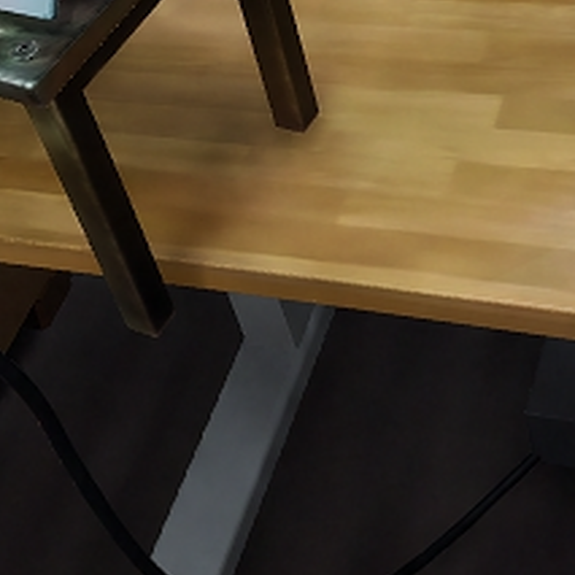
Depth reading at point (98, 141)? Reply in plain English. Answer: Roughly 67.8 cm.
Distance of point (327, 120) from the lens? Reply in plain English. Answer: 84.9 cm from the camera.
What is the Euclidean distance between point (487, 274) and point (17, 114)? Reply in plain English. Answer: It's about 33.5 cm.
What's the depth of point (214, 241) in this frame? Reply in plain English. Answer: Around 80.7 cm.
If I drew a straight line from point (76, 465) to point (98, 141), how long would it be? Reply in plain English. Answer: About 36.3 cm, straight-line.
